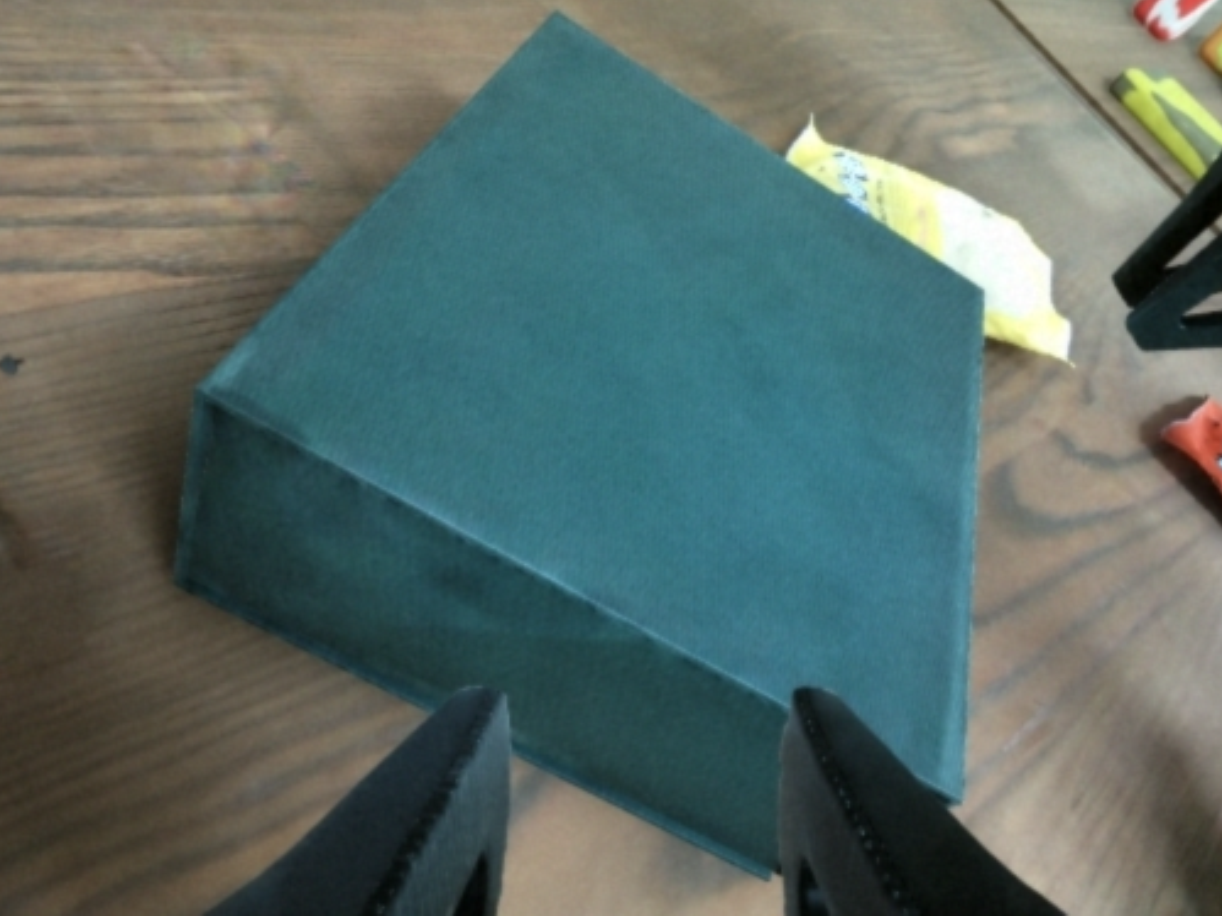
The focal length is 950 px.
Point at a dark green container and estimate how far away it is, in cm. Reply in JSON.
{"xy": [618, 295], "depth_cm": 25.2}
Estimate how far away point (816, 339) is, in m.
0.28
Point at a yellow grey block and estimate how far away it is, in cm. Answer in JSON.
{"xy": [1188, 145], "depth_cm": 79.6}
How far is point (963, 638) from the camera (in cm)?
24.0
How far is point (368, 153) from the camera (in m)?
0.36
